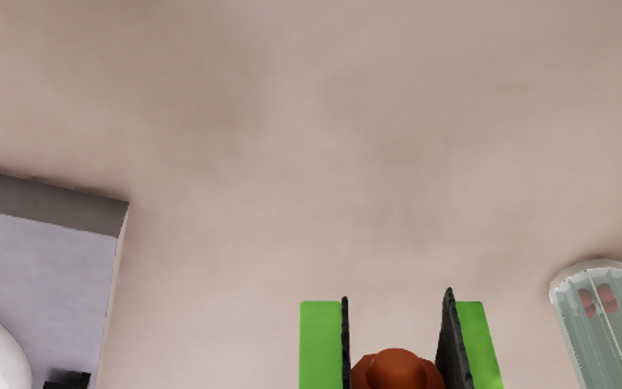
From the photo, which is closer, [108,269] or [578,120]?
[578,120]

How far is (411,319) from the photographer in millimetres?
211

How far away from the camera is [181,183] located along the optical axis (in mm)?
167

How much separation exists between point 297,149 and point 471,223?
5.8 centimetres

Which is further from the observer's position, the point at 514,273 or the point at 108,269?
the point at 514,273

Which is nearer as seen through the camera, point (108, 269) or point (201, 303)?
point (108, 269)

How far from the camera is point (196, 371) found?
237 mm

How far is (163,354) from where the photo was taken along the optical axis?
22.8 centimetres

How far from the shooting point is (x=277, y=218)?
176 mm

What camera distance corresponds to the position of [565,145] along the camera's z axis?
155mm

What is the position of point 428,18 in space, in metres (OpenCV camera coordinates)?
(0.026, -0.039, 0.131)

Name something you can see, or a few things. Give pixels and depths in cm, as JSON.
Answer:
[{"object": "vial", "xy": [590, 313], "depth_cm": 17.6}]

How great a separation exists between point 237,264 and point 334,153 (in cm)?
5.5

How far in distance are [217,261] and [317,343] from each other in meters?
0.10

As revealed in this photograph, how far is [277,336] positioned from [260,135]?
9.3 cm

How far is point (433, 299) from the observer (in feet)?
0.67

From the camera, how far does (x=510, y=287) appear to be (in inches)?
7.80

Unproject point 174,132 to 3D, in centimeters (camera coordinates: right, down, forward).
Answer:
(-3.5, -1.6, 15.4)
